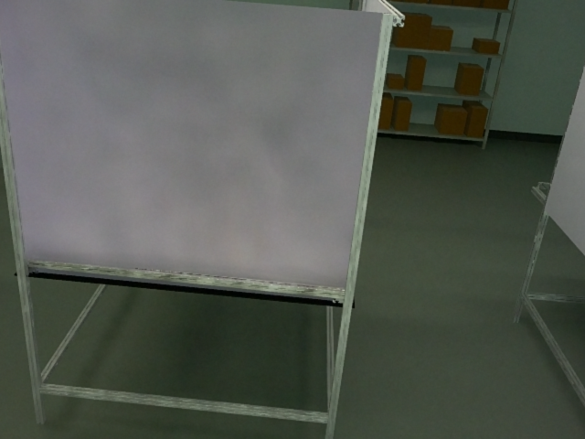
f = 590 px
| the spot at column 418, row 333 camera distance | 3.3 meters |
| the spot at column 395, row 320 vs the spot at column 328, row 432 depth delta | 1.0 meters |
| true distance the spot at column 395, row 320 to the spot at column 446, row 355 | 0.4 meters |
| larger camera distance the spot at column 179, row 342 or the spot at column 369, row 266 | the spot at column 369, row 266 |
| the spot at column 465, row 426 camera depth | 2.7 meters |
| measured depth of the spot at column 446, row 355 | 3.1 meters |
